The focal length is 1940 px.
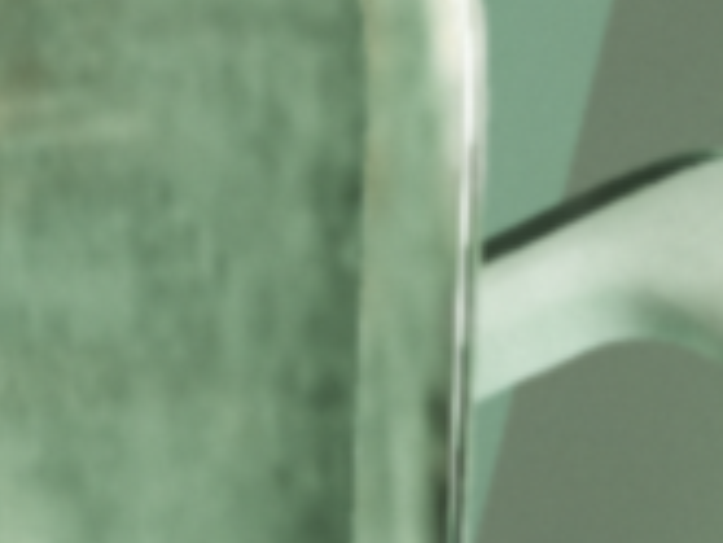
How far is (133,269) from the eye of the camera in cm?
18.2

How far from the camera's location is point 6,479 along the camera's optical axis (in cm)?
19.9

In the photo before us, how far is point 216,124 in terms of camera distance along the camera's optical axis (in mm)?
172

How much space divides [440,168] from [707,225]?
533mm

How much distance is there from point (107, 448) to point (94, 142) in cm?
2.9

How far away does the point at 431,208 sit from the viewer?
129mm

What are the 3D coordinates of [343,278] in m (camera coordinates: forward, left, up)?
(0.161, 0.001, -0.001)

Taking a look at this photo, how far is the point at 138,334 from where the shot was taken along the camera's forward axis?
7.16 inches

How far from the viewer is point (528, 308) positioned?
68.6 cm

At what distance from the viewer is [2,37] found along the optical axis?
0.194 metres

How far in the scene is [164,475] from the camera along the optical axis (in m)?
0.180

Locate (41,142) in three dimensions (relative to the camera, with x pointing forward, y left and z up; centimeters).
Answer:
(19.1, 3.1, 1.3)

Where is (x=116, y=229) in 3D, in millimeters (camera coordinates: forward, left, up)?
(183, 23, 4)

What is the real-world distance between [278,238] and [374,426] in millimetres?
36

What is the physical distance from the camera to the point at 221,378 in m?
0.174
